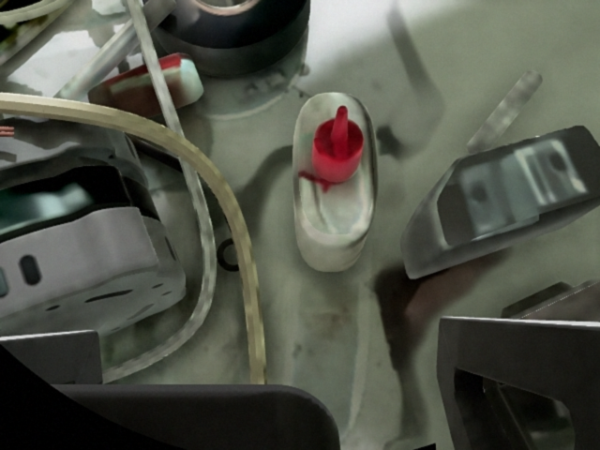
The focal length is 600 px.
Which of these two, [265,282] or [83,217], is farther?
[265,282]

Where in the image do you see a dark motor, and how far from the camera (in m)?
(540, 194), 0.193 m

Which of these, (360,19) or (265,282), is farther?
(360,19)

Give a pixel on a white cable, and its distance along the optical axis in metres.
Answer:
(156, 352), 0.233 metres

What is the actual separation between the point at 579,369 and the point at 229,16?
0.228m

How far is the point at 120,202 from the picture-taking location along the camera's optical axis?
0.184 metres

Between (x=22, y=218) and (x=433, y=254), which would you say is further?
(x=433, y=254)

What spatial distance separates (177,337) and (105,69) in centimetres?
12.0

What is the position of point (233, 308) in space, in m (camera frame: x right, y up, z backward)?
(-0.027, -0.035, -0.248)

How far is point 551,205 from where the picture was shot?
0.192 metres

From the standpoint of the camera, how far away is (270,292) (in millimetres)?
249

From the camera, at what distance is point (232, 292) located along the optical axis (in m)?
0.250

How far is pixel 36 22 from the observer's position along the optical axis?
278 mm

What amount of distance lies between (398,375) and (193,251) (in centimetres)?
9.9

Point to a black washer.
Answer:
(232, 267)

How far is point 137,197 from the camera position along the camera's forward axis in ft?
0.652

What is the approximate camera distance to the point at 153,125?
184 millimetres

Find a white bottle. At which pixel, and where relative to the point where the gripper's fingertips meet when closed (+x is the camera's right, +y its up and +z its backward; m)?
(337, 242), offset (0.020, 0.023, -0.068)

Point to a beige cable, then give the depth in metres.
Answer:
(43, 103), 0.173 metres

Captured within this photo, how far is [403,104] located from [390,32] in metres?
0.039

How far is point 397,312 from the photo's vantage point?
0.247 metres

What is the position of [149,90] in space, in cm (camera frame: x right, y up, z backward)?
(-6.4, 5.7, -25.4)
